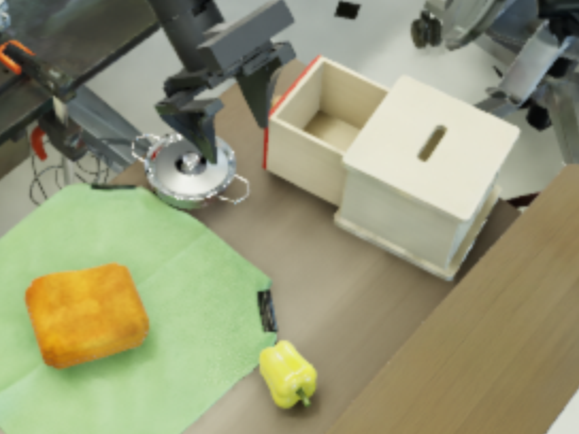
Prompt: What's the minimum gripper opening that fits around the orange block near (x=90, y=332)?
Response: Approx. 10.3 cm.

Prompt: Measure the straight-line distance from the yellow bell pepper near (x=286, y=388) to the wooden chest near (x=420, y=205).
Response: Approx. 23.4 cm.

